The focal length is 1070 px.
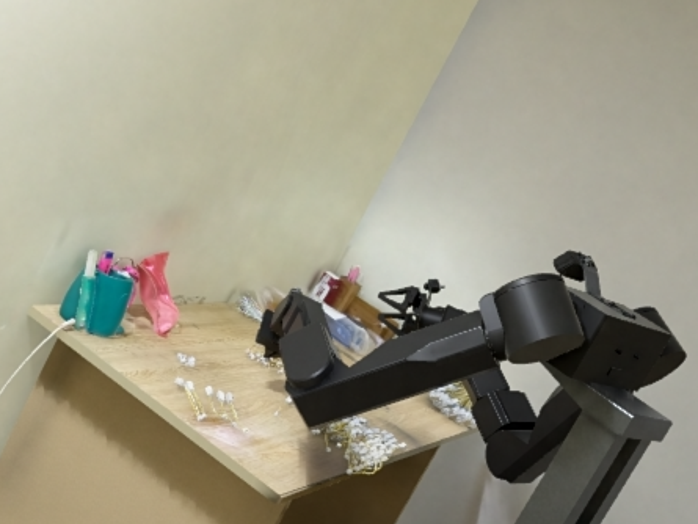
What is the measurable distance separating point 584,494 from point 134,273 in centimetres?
95.1

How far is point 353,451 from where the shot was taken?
6.831 ft

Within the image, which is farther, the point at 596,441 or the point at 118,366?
the point at 118,366

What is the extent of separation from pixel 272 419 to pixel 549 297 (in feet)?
2.140

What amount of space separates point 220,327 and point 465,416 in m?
0.656

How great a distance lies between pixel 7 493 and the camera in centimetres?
209.0

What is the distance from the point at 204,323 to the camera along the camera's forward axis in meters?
2.366

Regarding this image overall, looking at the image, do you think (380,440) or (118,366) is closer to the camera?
(118,366)

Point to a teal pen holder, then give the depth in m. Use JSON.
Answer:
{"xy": [107, 311], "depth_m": 1.968}

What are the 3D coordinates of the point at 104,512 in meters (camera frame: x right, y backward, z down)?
(-0.459, -1.996, 0.469)

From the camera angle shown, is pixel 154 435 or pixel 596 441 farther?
pixel 154 435

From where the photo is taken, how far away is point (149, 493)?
1.956m

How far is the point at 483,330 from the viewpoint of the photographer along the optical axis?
1.657 m

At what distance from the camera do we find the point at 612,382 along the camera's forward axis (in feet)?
5.938

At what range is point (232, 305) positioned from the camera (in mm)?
2615

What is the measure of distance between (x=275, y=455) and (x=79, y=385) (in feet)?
1.399

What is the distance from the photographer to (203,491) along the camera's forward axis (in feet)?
6.271

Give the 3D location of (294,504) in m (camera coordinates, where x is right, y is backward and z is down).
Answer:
(-0.141, -2.742, 0.619)
